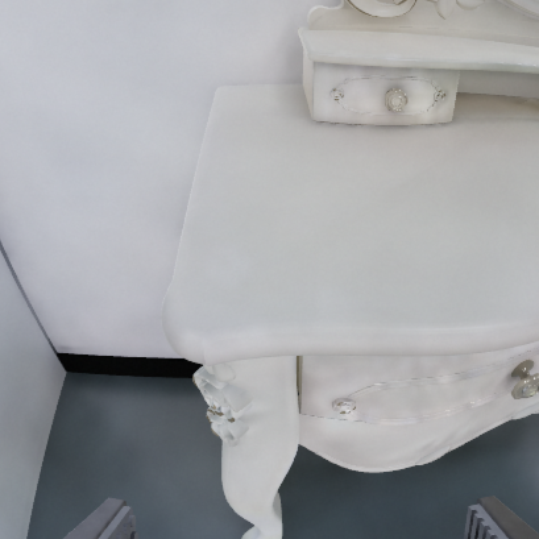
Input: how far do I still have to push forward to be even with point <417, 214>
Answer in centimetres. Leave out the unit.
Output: 24.6
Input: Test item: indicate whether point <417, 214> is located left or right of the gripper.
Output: right
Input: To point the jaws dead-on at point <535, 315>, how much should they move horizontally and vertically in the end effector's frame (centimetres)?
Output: right: 16.0, then up: 3.8
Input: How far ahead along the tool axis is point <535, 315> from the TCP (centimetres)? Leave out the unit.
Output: 16.1
